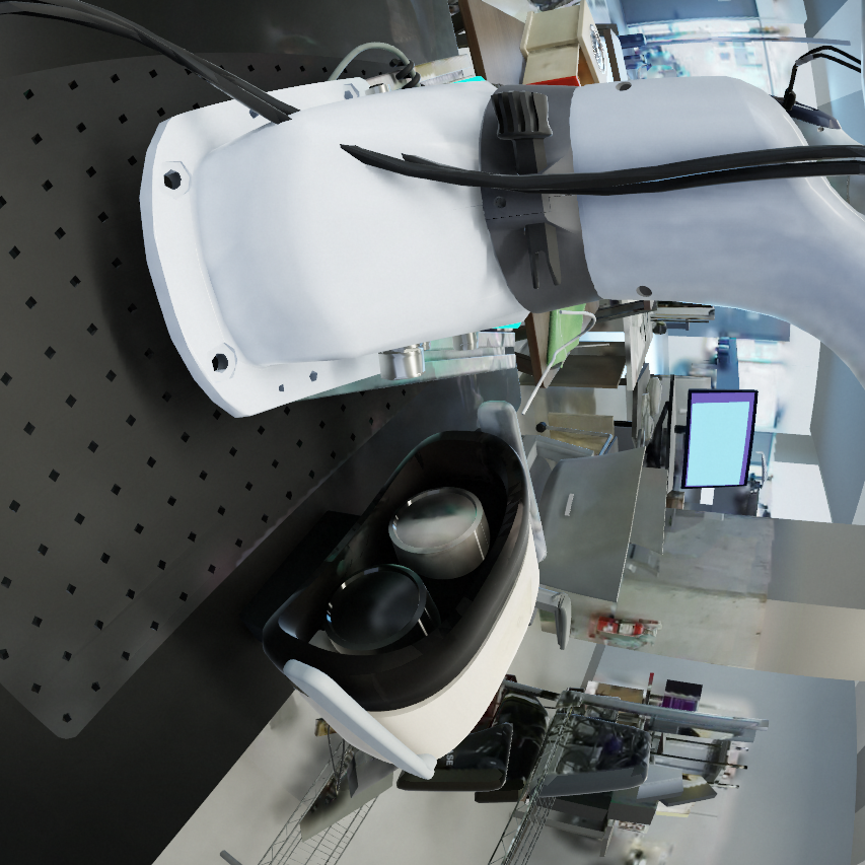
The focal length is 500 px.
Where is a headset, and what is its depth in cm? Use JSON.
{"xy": [365, 625], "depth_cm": 22.1}
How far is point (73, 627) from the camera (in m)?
0.183
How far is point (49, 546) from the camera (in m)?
0.174
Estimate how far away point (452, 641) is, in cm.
20.9
